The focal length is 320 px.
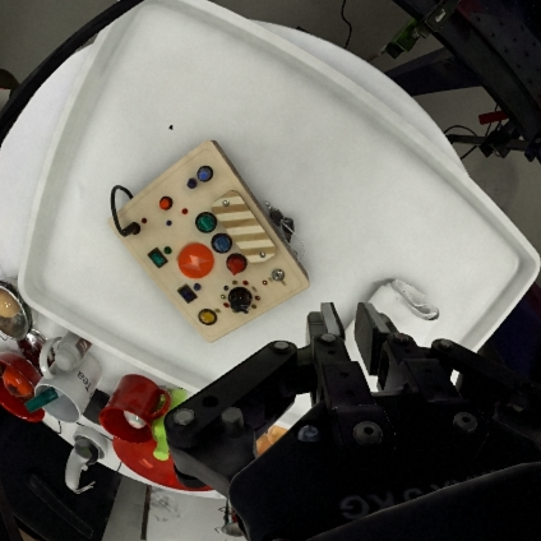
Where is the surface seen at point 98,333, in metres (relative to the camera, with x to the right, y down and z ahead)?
(-0.245, 0.089, 0.411)

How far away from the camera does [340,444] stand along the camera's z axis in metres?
0.064

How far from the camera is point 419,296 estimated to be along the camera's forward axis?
0.399 meters

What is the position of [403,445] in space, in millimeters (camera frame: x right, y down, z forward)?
(33, 44, 68)

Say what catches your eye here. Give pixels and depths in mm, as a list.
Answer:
- red mug (124, 398): 416 mm
- brown egg (3, 304): 367 mm
- red bowl (13, 407): 466 mm
- wooden busy board (197, 257): 350 mm

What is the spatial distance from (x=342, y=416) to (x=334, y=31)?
44.91 inches

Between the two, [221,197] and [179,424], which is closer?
[179,424]

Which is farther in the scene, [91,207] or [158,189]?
[91,207]

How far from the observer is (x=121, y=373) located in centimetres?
47.1

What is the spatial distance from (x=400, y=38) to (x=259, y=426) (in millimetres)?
410

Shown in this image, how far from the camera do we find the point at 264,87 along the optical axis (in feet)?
0.997

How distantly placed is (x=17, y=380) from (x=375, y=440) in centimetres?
61.3

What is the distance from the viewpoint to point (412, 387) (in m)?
0.087

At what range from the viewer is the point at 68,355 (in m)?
0.378

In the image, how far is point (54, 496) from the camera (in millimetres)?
654

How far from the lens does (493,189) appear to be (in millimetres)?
1053

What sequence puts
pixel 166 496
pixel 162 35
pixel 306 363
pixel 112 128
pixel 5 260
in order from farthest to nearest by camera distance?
pixel 166 496, pixel 5 260, pixel 112 128, pixel 162 35, pixel 306 363

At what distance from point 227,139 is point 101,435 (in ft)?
1.983
